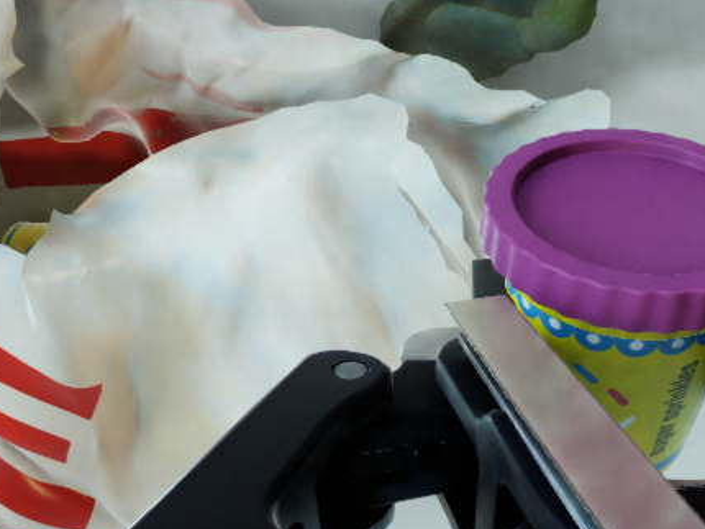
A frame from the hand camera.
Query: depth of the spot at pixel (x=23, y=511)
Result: Roughly 392 mm
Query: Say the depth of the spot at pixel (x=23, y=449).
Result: Roughly 374 mm
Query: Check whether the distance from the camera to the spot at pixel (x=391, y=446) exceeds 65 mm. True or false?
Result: True
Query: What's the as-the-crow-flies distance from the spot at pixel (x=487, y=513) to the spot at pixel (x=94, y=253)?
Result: Roughly 214 mm
